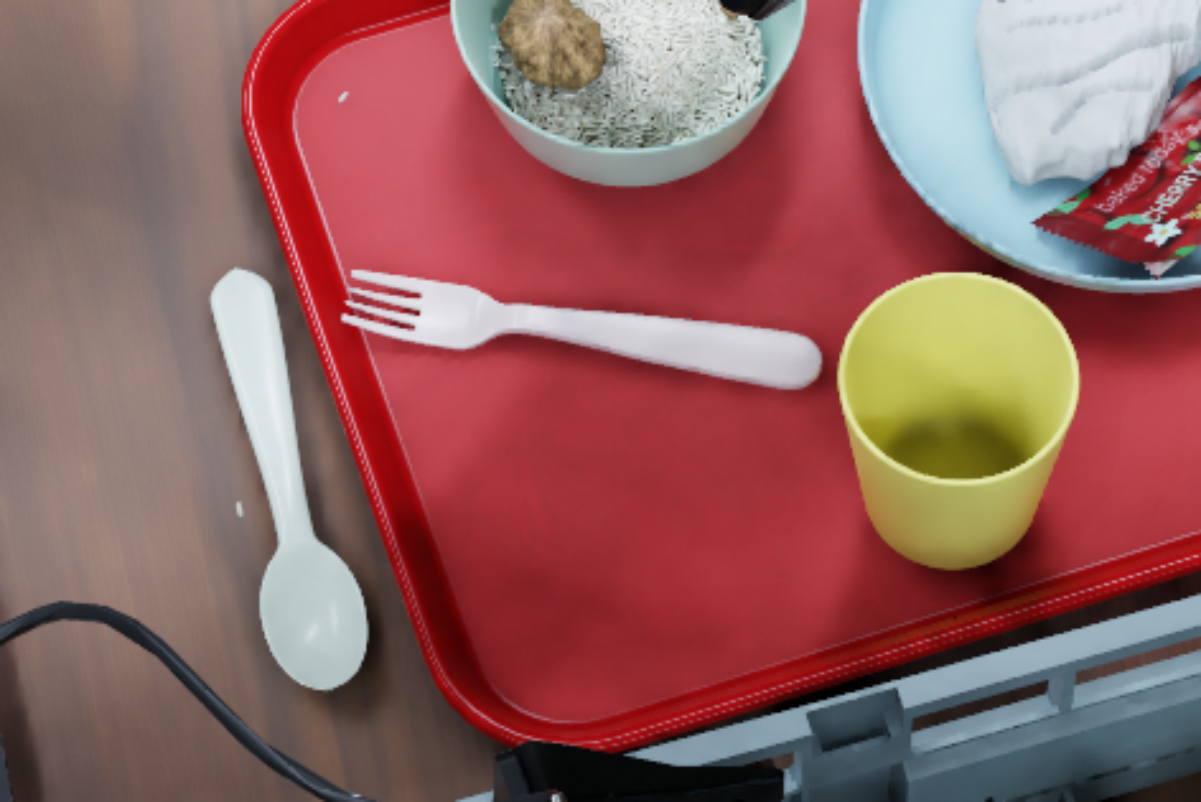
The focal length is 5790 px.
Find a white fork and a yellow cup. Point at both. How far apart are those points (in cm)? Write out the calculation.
White fork: pixel (800, 362), depth ≈ 191.8 cm
Yellow cup: pixel (983, 357), depth ≈ 187.7 cm
Difference in the image plane ≈ 5.9 cm
Depth difference = 191.8 - 187.7 = 4.1 cm
Straight-line distance = sqrt(difference in the image plane^2 + depth difference^2) = sqrt(5.9^2 + 4.1^2) = 7.2 cm
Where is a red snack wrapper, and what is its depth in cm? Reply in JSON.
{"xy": [1148, 197], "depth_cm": 194.2}
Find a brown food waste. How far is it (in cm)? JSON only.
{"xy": [535, 34], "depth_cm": 194.8}
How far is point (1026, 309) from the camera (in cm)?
184.5
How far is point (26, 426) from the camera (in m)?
1.919
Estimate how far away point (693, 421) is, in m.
1.913
